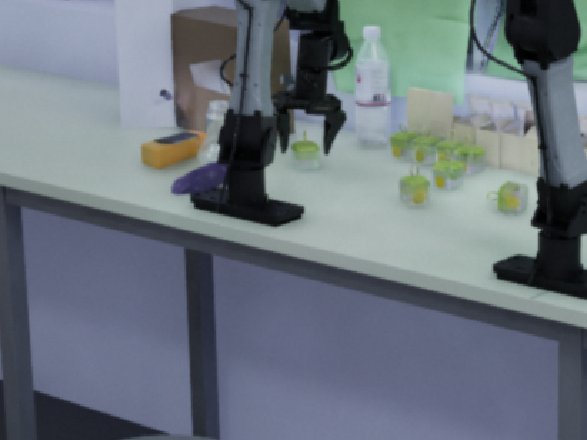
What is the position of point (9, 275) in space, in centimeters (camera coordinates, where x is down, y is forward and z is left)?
(9.9, 398.0, 51.2)

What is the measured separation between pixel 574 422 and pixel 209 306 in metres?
1.357

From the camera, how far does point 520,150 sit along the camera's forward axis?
377.5cm

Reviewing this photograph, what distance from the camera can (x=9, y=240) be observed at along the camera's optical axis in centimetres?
396.6

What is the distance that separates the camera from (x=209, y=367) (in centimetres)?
442.5

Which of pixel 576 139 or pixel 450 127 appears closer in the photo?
pixel 576 139

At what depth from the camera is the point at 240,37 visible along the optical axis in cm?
354.6

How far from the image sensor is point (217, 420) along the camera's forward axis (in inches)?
176.07

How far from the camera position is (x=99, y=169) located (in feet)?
12.729

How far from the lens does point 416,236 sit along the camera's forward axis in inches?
135.56

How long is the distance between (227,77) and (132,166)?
26.3cm

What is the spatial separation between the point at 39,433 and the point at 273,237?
1.384m

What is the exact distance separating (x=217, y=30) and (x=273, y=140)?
1.661ft

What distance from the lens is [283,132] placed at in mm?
3803

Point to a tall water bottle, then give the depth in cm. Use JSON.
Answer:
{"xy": [379, 99], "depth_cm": 395.9}

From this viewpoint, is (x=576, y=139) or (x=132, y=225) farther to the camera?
(x=132, y=225)

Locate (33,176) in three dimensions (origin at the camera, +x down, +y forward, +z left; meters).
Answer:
(-0.075, 3.845, 0.452)
